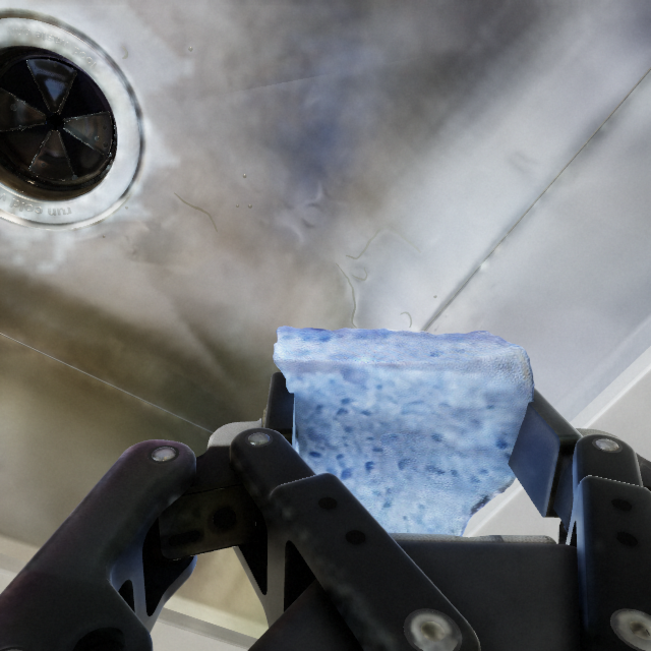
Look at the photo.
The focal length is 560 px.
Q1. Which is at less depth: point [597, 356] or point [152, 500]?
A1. point [152, 500]

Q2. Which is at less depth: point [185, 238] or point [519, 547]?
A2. point [519, 547]

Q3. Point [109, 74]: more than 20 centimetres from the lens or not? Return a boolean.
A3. true

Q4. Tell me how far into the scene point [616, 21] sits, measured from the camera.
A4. 33.0 centimetres

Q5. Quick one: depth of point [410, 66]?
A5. 33.3 centimetres

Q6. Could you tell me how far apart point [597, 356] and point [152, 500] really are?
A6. 23.6 centimetres

